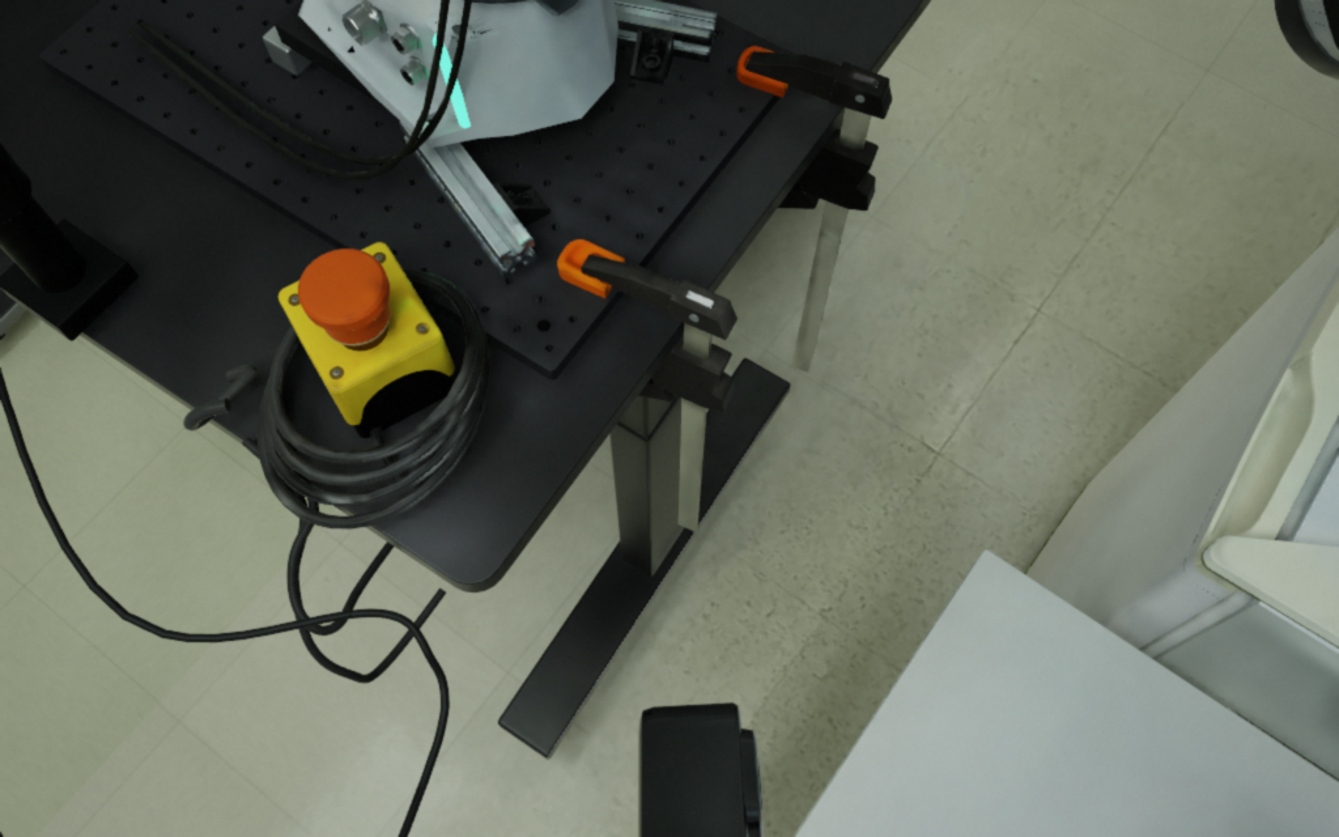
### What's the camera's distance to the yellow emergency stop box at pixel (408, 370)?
Approximately 67.4 centimetres

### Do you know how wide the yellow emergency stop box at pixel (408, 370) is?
Approximately 7.2 centimetres

